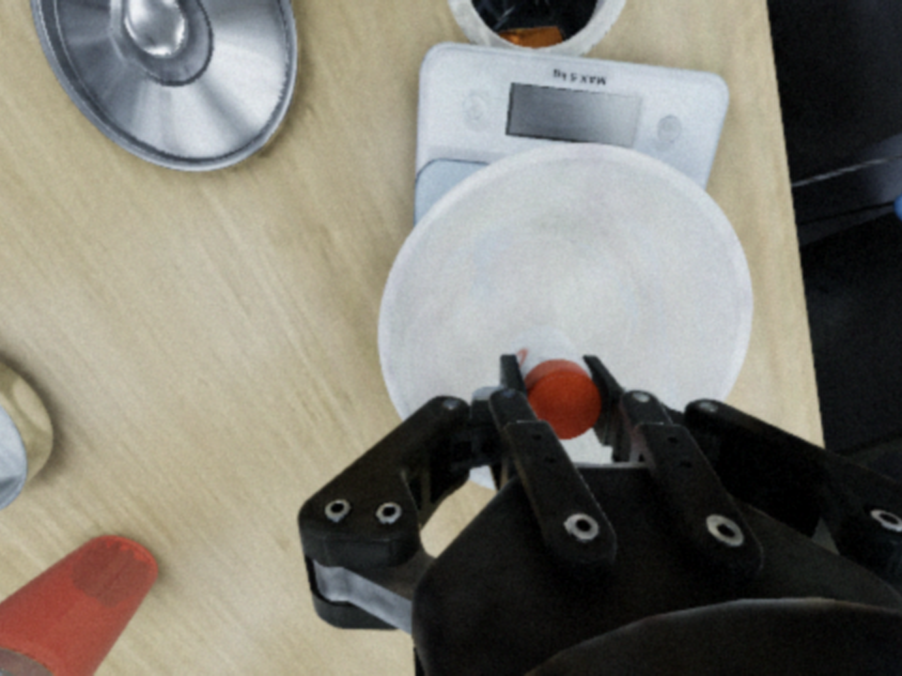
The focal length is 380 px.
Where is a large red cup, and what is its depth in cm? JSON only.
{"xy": [109, 581], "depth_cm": 25.5}
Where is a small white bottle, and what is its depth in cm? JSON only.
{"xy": [551, 340], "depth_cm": 16.1}
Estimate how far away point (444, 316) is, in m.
0.194
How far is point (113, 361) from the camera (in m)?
0.240
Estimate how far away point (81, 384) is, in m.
0.244
